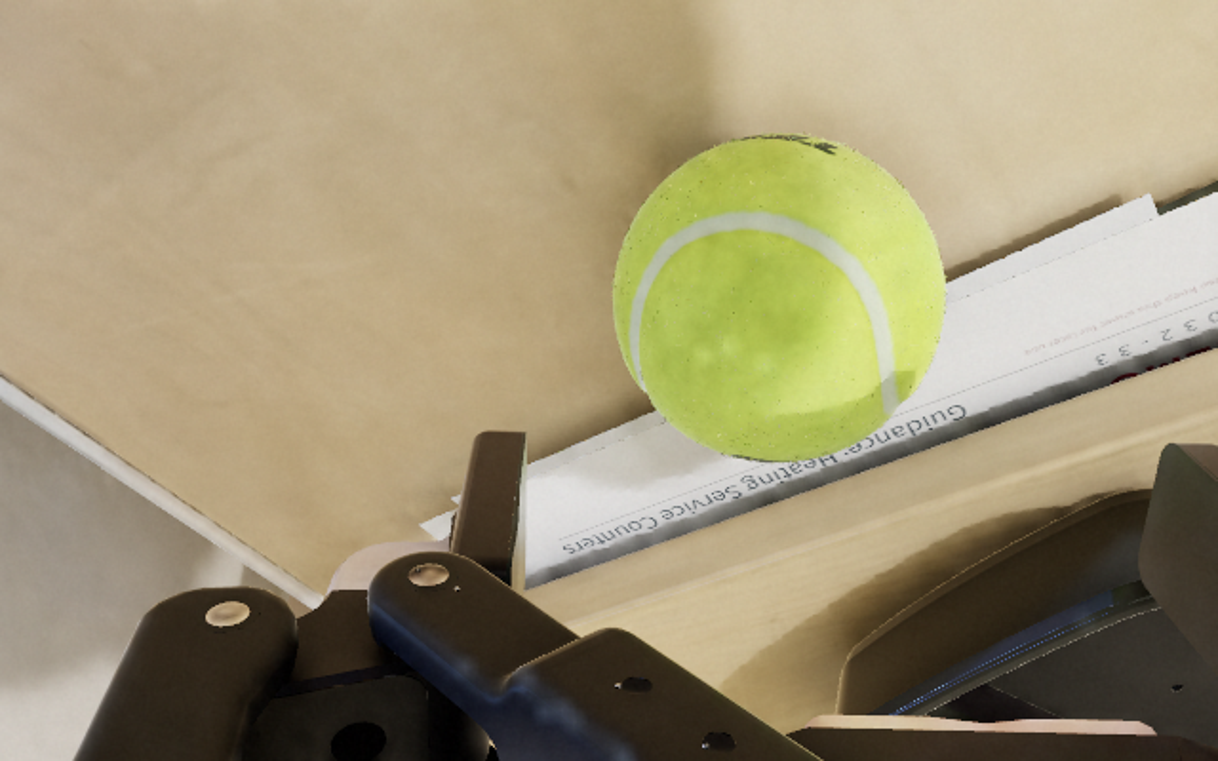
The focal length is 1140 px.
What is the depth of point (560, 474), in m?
0.318
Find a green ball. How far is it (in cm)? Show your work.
Location: (773, 324)
Endpoints: (662, 414), (898, 178)
Size in pixels = √((898 - 662)² + (414 - 178)²) = 334 px
Actual size ≈ 6.4 cm
Distance from the camera = focal length · actual size / size in pixels = 1140 · 6.4 / 334 = 21.8 cm
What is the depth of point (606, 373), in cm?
30.0
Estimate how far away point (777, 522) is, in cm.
30.6
